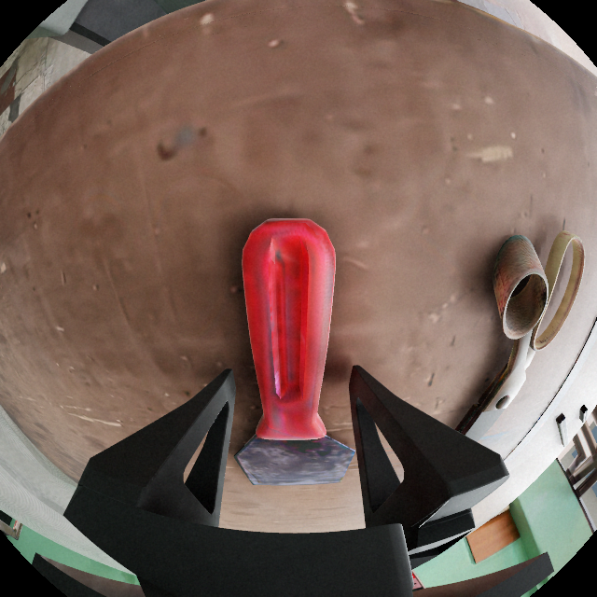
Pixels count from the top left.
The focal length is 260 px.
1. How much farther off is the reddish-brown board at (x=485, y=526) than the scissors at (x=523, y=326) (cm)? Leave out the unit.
43.7
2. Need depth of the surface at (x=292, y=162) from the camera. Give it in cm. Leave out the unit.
7.7
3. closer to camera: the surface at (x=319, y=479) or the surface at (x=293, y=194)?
surface at (x=293, y=194)
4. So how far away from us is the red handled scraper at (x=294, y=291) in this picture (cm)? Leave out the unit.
8.2
